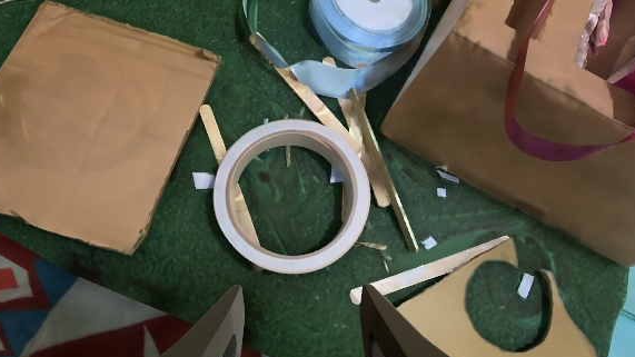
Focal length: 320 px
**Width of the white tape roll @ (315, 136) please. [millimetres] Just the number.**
98

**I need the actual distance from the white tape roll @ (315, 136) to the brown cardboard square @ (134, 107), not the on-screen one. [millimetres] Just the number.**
124

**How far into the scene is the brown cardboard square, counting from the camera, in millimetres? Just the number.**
215

